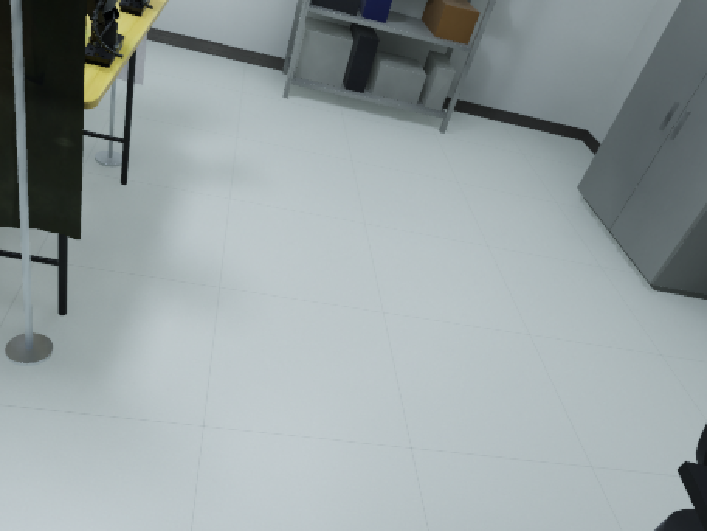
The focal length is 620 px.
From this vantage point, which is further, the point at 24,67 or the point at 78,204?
the point at 78,204

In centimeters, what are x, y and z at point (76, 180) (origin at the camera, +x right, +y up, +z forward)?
(-66.0, 20.0, 145.5)

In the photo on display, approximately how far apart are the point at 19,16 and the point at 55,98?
192mm

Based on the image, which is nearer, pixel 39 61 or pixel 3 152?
pixel 39 61

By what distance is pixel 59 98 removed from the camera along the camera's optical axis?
133.9 cm

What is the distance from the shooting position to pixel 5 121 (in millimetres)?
1360

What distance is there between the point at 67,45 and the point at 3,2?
0.138 metres

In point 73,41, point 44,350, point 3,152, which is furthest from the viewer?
point 44,350

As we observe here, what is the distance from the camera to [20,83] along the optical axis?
1260mm

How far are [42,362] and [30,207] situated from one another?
45.4cm

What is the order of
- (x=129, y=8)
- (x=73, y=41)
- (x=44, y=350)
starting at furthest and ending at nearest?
(x=129, y=8), (x=44, y=350), (x=73, y=41)

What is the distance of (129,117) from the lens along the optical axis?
231.6cm

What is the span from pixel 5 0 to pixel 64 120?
0.255 meters

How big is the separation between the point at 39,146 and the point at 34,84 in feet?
0.491

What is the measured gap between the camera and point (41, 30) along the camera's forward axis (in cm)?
125.1

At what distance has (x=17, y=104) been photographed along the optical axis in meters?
1.284

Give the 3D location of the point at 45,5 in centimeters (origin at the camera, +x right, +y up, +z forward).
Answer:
(-62.1, 52.1, 123.2)

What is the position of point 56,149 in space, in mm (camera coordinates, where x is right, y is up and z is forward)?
(-687, 266, 1412)

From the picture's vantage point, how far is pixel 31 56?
127.9 cm

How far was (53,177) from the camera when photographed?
1.452 m

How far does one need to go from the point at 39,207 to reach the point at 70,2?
0.510m

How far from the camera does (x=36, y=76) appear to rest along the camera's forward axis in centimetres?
130.6
